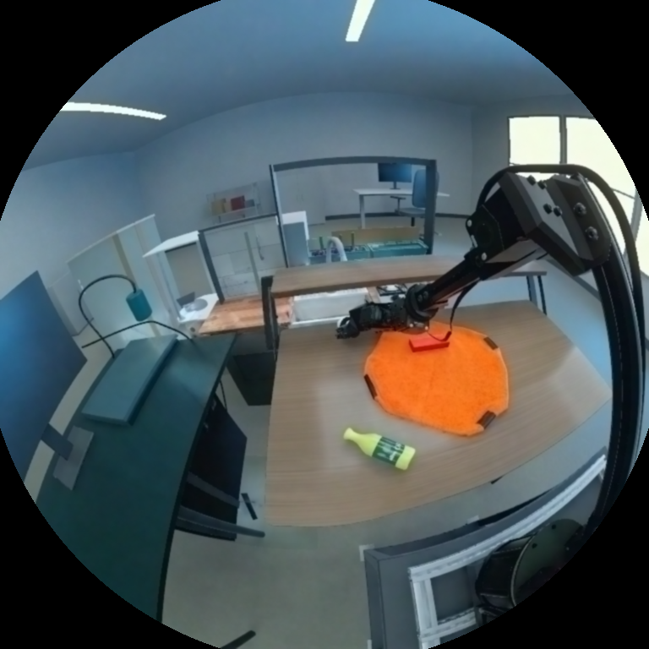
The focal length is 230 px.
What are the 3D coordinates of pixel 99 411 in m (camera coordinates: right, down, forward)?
(-0.662, 0.257, 0.427)

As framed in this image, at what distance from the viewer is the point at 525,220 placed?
69 millimetres

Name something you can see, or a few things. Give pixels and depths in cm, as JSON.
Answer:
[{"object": "orange cloth", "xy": [467, 379], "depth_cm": 38.2}, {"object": "laptop", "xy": [115, 390], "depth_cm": 49.5}]

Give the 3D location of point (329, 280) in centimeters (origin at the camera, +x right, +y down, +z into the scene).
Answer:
(1.0, -9.1, 47.8)

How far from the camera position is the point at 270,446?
328mm

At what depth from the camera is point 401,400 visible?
1.218 feet

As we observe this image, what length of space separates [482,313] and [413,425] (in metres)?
0.405

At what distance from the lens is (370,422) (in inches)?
13.73

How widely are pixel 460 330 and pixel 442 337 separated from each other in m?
0.072

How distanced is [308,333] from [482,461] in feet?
1.454

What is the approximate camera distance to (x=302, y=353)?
49.4 cm

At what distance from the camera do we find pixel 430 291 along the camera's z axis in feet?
0.779

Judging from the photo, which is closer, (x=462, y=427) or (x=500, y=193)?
(x=500, y=193)

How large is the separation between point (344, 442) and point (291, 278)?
34.8cm

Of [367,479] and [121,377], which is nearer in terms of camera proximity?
[367,479]

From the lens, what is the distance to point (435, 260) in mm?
523

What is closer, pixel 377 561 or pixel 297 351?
pixel 377 561

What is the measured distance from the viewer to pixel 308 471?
291 mm
